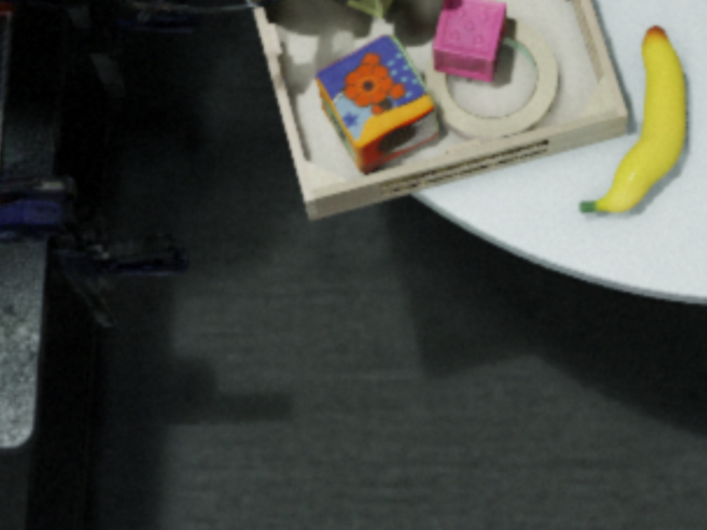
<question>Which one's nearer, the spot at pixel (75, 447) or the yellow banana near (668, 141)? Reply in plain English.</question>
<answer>I'd say the yellow banana near (668, 141).</answer>
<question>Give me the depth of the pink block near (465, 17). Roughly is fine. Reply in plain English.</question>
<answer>Around 6 feet.</answer>
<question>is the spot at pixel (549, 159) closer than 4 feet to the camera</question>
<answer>no</answer>
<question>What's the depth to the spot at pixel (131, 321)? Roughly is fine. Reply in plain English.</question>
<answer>Close to 8 feet.</answer>
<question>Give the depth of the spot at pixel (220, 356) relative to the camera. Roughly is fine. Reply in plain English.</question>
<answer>Somewhere near 8 feet.</answer>
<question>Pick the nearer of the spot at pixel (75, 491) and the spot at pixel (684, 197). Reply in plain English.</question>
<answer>That would be the spot at pixel (684, 197).</answer>
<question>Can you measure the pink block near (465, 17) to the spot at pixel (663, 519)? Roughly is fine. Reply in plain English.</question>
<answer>Around 3 feet.</answer>
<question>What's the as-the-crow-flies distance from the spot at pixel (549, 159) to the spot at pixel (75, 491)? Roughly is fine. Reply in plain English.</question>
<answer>About 3 feet.</answer>
